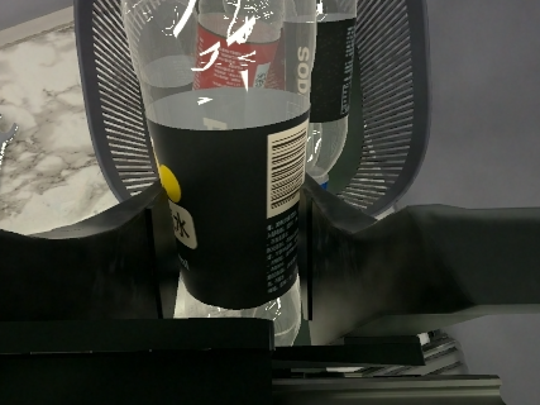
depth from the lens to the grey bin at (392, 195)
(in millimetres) 244 millimetres
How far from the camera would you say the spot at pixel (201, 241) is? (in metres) 0.116 metres
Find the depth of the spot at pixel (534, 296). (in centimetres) 3.5 centimetres
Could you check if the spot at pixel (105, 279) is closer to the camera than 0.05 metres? no
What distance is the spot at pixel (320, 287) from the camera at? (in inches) 4.0 inches
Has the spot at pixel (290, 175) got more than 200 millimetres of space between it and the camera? no
